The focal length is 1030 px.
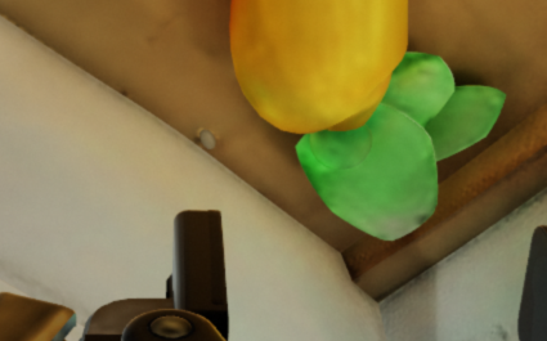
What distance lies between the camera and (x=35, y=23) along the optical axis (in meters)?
0.262

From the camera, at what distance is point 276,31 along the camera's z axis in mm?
228

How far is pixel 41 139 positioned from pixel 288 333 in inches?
3.21

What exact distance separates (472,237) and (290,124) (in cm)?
8.6

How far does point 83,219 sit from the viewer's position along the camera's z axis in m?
0.230

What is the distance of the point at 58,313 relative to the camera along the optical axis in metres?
0.116

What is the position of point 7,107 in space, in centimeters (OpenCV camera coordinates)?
(-6.2, -1.5, 23.5)

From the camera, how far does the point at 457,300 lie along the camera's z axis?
29.4 cm

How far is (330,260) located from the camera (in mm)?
312

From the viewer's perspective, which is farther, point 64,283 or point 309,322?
point 309,322

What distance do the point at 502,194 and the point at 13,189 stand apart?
14.2 cm

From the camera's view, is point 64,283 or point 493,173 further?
point 493,173

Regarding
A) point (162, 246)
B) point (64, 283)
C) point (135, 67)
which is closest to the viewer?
point (64, 283)

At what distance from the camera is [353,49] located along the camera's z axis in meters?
0.228

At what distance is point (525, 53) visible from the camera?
0.278m

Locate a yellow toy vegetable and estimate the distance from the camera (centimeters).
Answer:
(337, 40), 22.6 centimeters

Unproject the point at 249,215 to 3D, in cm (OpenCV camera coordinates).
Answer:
(-0.7, 1.3, 29.1)

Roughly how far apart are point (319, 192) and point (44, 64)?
8.0 cm
